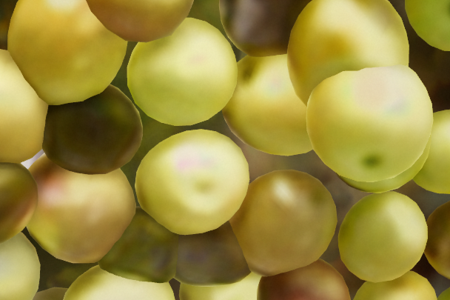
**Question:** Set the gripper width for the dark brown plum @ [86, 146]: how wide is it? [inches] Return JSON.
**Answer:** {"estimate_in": 1.3}

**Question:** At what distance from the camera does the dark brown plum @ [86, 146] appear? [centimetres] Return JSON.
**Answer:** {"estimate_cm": 20.4}

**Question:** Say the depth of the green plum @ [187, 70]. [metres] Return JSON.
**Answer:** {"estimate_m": 0.201}

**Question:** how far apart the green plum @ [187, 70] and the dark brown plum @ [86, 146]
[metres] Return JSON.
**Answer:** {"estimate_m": 0.039}

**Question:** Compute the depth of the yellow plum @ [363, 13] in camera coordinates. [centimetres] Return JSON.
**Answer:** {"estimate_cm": 18.6}

